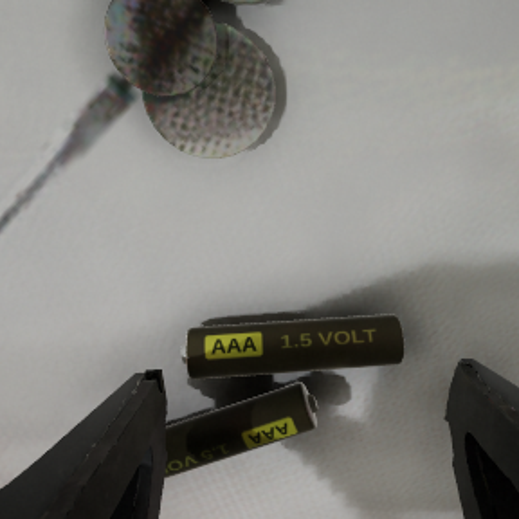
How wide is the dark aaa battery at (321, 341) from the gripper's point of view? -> About 1.0 centimetres.
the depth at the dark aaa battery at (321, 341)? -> About 9.9 centimetres.
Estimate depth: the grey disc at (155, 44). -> About 8.1 centimetres.
